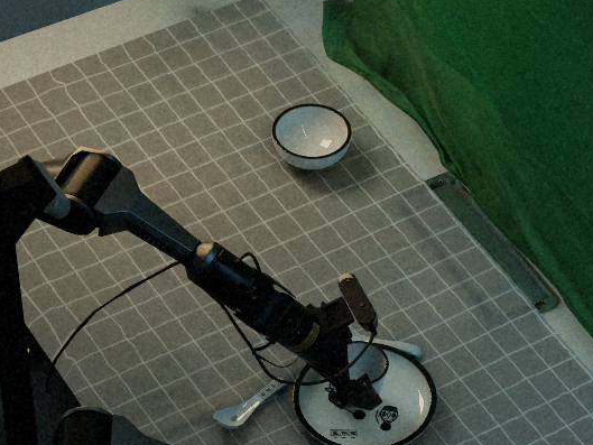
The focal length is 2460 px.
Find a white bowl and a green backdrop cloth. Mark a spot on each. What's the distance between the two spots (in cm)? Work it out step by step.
White bowl: at (326, 140), depth ~ 356.1 cm
Green backdrop cloth: at (515, 16), depth ~ 324.5 cm
Offset across the image ~ 31.7 cm
Depth offset = 356.1 - 324.5 = 31.6 cm
Total distance = sqrt(offset across the image**2 + depth offset**2) = sqrt(31.7**2 + 31.6**2) = 44.8 cm
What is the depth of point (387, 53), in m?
3.645
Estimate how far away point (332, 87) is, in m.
3.653
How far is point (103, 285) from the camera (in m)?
3.354
